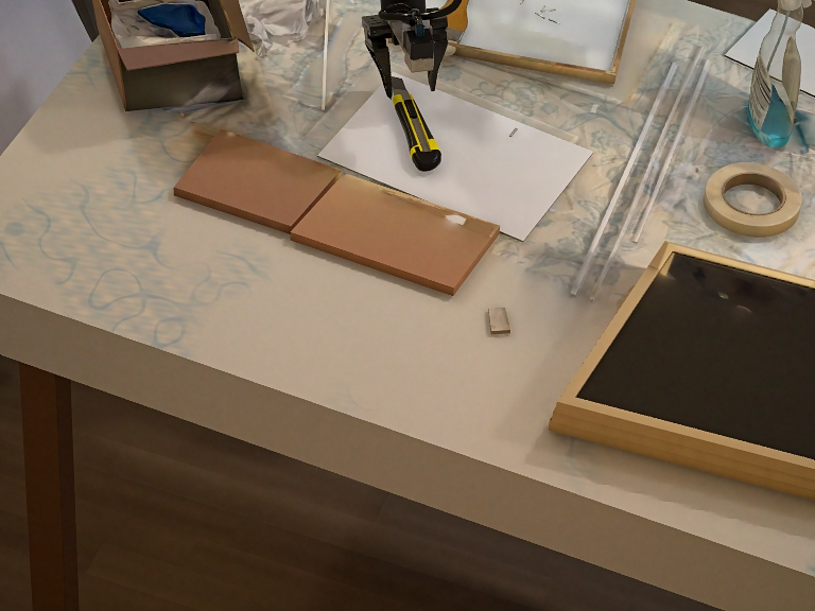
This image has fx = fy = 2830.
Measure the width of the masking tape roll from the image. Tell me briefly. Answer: The estimated width of the masking tape roll is 0.12 meters.
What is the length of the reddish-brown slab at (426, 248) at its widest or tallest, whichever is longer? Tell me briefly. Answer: Along its longest axis, the reddish-brown slab at (426, 248) measures 0.22 meters.
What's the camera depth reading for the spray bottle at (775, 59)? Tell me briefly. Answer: The spray bottle at (775, 59) sits 3.56 meters from the camera.
